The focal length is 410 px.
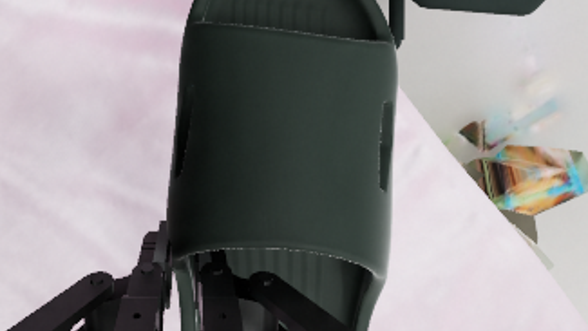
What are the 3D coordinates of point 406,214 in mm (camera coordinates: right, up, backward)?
(80, -35, -366)

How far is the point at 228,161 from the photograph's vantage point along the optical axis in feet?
0.538

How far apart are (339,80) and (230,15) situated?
0.064 meters

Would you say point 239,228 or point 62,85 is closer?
point 239,228

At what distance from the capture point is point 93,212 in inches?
12.33

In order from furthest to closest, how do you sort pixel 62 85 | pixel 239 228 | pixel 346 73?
pixel 62 85, pixel 346 73, pixel 239 228

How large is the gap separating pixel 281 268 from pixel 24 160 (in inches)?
8.76

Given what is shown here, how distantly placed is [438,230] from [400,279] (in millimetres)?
49

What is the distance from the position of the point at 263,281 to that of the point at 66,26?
0.825 feet

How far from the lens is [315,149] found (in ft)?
0.567

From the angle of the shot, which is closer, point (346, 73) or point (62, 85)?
point (346, 73)

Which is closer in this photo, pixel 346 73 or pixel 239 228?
pixel 239 228

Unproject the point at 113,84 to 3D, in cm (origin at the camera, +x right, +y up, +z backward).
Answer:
(-14.2, 6.3, -29.7)

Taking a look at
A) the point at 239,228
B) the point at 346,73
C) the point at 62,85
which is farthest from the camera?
the point at 62,85

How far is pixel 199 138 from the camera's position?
17.1 centimetres

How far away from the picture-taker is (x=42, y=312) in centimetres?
12.9

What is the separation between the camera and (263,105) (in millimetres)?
170

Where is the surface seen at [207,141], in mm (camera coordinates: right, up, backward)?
(-37, 10, -169)

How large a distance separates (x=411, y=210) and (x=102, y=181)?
0.808 feet

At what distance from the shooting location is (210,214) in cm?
16.1

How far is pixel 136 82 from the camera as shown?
300 mm

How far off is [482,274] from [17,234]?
374 millimetres

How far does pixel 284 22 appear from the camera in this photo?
0.207 metres
